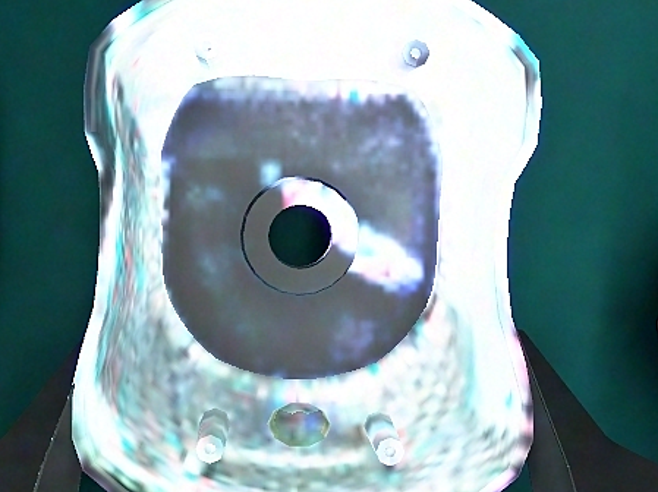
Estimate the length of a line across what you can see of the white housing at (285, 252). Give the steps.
Real size: about 6.5 cm
Endpoints: (100, 248), (506, 257)
Apparent size = sqrt((506 - 100)^2 + (257 - 248)^2) = 406 px
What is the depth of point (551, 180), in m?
0.199
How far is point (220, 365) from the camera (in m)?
0.171
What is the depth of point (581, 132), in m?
0.199
